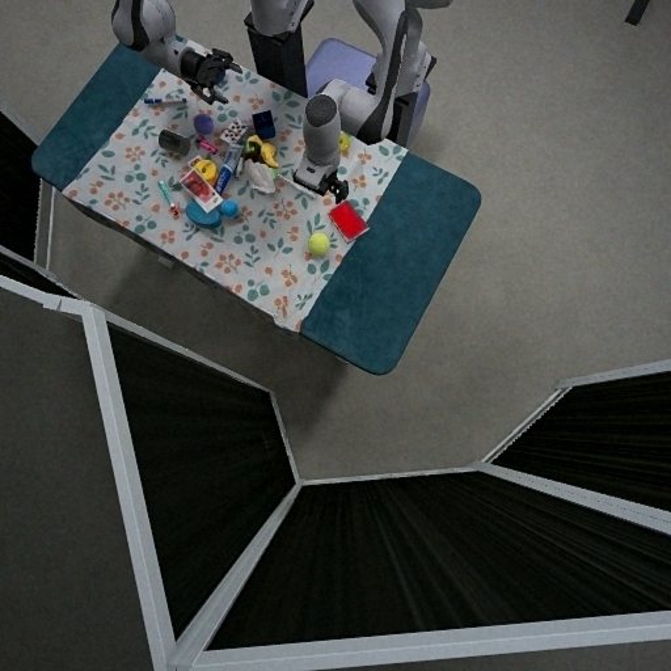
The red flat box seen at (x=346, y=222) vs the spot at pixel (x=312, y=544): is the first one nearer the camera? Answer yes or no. no
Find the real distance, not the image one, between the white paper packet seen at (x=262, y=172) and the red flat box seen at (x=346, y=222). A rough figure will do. 0.3m
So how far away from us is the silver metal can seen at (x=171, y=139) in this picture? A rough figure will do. 1.4m or so.
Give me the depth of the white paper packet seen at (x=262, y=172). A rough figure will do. Around 1.4m.
